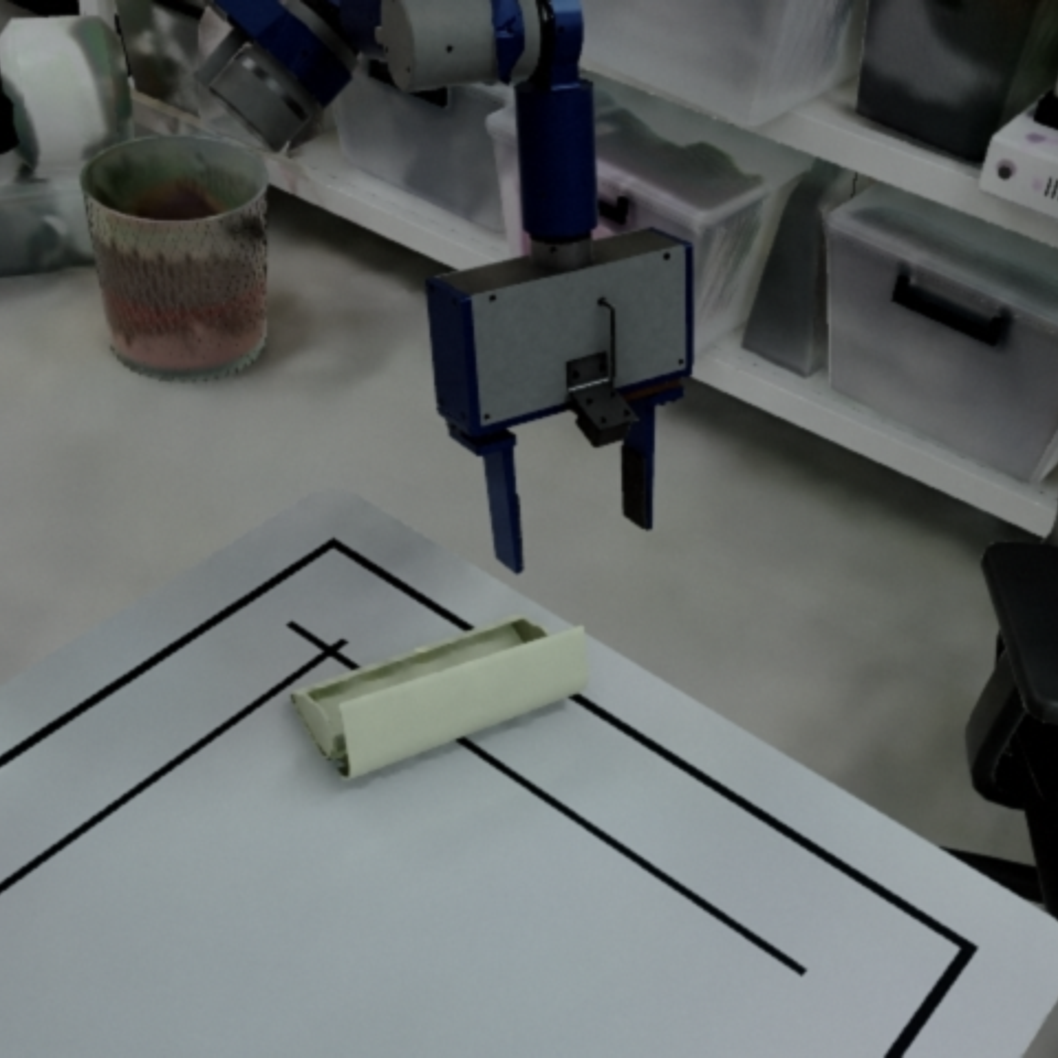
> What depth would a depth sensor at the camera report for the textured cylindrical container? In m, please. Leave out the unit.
2.34
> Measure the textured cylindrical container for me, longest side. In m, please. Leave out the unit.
0.40
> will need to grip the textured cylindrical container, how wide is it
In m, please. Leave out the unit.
0.26
